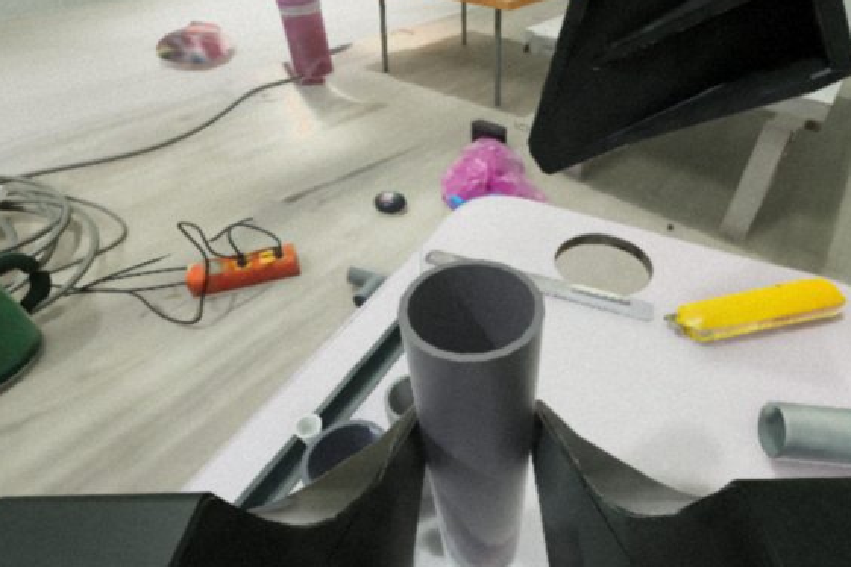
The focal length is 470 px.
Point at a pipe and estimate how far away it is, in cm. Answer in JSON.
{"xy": [460, 313], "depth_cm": 12.8}
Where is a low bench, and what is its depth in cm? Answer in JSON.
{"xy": [813, 103], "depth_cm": 65.5}
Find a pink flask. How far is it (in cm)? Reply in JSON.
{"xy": [311, 35], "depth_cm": 133.7}
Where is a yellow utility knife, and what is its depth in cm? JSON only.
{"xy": [731, 320], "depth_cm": 34.3}
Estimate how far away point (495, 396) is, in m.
0.104
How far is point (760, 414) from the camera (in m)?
0.291
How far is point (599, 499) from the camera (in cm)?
7.5
